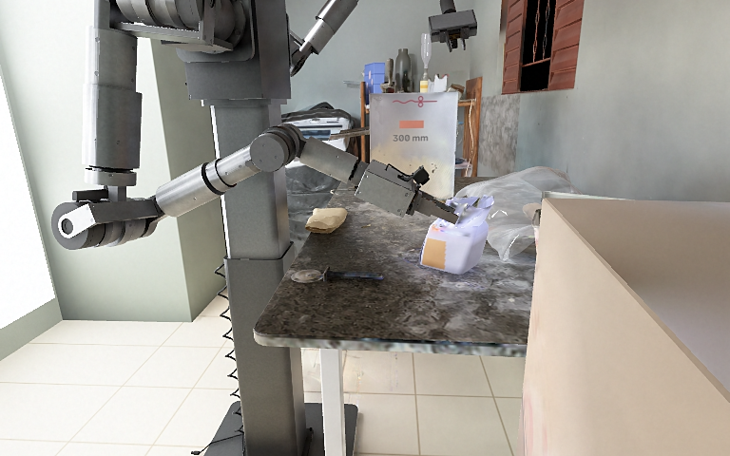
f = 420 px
**I want to know how far the beige dough @ column 320, row 219 is from the camera. Answer in inches. Digits only.**
49.3

**How far back from the surface at column 223, row 190 is the surface at column 264, row 421 along the optical axis, in inches? Digits only.**
21.6

**Would you say the lilac white bag @ column 470, row 235 lies more than 20 inches from where the camera is?**
yes

